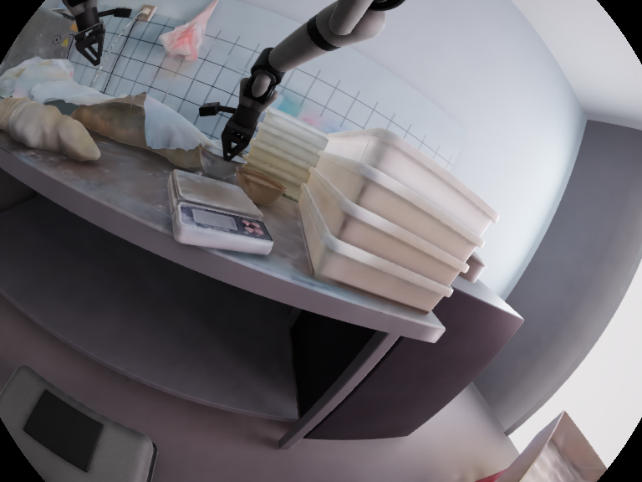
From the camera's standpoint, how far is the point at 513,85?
1040mm

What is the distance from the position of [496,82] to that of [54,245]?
2417 mm

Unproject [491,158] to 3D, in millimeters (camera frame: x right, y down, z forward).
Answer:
(1016, -492, 1214)

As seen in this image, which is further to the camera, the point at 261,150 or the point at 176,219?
the point at 261,150

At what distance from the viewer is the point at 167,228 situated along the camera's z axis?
30.3cm

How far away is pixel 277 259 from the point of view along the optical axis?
15.52 inches

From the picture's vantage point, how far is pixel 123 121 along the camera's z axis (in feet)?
1.569

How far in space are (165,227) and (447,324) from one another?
27.79 inches

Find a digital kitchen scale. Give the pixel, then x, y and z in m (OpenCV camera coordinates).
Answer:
(210,217), at (-0.154, -0.032, 0.328)

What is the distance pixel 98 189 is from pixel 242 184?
1.132 ft

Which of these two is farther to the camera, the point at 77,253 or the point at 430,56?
the point at 430,56

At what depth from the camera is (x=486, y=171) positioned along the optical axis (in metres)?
1.243

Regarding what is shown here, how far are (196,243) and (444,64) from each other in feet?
4.538

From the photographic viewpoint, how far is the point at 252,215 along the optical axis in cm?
40.8

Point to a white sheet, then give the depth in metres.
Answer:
(183, 132), 0.528 metres

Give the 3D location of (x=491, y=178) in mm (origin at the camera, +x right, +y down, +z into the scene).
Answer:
(1038, -380, 1266)

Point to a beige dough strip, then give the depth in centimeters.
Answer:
(61,139), 26.7 centimeters

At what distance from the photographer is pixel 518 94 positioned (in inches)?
42.02

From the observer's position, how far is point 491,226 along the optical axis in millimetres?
1403
